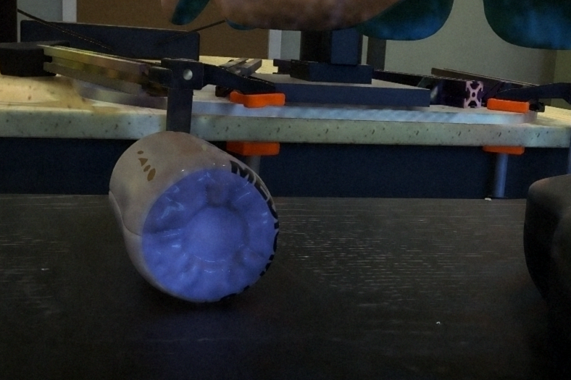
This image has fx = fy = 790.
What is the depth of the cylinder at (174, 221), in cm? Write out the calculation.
True size ≈ 5.0 cm
Opposite edges: (124, 241), (266, 187)
Apparent size = √((266 - 124)² + (241 - 187)²) = 152 px
Depth = focal length × true size / apparent size = 790 × 5.0 / 152 = 26.0 cm
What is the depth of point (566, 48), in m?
0.25
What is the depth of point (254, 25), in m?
0.13
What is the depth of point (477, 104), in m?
0.75
